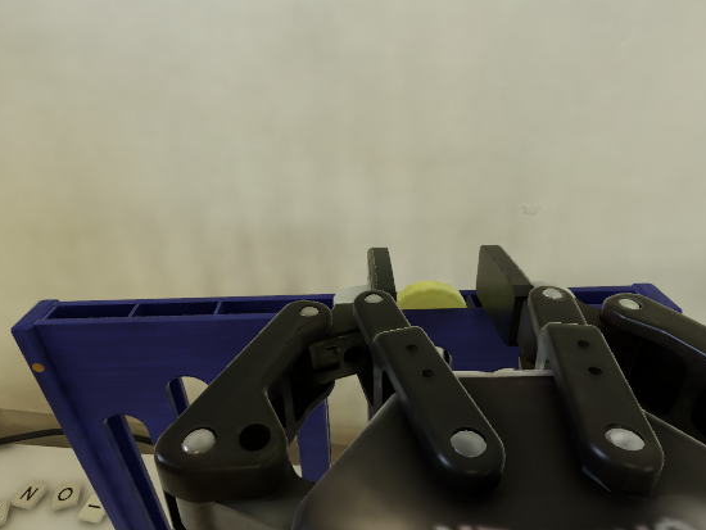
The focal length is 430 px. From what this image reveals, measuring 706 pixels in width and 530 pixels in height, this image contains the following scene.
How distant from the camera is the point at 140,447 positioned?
50.8cm

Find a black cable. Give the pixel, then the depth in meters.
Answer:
(44, 431), 0.417 meters

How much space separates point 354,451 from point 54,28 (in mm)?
334

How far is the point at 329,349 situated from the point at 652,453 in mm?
73

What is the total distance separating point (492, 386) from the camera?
0.095 m

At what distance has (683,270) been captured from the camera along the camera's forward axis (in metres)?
0.312

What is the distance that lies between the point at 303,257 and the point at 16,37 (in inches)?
9.62

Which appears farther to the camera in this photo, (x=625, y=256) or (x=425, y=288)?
(x=625, y=256)

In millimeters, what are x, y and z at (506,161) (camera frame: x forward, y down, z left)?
(286, -69, -101)

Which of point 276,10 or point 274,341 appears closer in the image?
point 274,341

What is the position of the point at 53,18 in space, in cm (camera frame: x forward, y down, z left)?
(27.2, -15.9, 19.4)

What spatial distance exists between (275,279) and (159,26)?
195mm

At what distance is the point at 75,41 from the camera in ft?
0.913

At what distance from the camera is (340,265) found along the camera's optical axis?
34.4cm

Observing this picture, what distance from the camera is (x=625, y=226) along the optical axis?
30.0cm

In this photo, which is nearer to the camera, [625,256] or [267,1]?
[267,1]

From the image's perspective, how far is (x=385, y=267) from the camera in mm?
148

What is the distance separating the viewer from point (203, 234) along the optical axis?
1.129 feet
